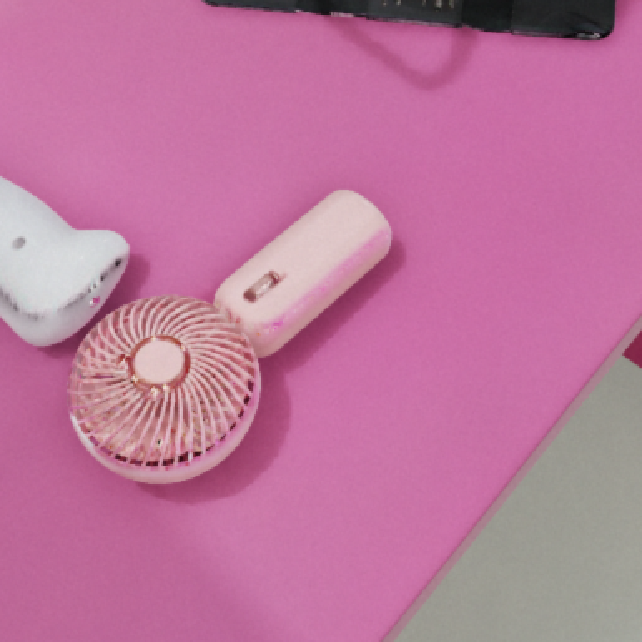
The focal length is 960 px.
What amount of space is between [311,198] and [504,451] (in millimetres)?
135

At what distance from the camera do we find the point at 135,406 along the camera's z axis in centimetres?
33.5

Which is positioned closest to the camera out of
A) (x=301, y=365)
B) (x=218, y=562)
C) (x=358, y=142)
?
(x=218, y=562)

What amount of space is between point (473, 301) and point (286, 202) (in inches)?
3.62

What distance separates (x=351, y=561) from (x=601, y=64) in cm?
25.2

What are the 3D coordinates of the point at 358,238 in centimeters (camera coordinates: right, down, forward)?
(1.5, -3.2, 37.4)

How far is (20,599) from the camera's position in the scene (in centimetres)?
35.8

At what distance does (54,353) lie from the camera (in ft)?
1.297

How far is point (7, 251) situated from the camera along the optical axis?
1.246ft

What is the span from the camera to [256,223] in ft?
1.359

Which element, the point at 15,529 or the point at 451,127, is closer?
the point at 15,529

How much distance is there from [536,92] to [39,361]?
9.78 inches

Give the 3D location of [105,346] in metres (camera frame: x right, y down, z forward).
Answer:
(-0.079, 0.009, 0.357)

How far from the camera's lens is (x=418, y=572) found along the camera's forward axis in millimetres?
353

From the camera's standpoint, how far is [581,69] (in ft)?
1.437

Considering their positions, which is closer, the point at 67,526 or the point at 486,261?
the point at 67,526

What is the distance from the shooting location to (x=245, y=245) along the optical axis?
41.0 centimetres
